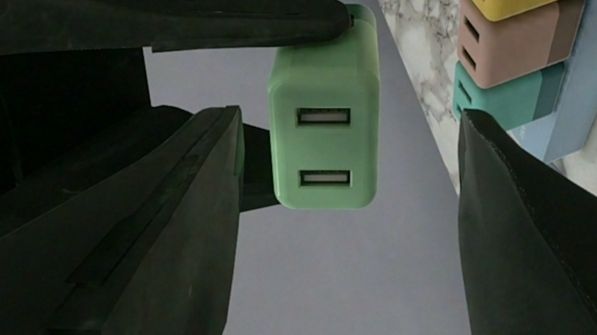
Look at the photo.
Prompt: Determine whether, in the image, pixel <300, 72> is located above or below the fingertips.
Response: Above

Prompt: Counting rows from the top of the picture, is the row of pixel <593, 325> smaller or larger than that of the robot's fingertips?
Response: Larger

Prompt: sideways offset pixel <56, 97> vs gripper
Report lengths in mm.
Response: 87 millimetres to the left

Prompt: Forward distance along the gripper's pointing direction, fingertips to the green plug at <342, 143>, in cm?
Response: Approx. 1.4 centimetres

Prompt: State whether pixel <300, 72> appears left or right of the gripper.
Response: Left

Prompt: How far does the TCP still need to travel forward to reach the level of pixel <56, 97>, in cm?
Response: Approx. 5.0 centimetres

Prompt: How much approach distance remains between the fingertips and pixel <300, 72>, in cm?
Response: Approx. 1.2 centimetres

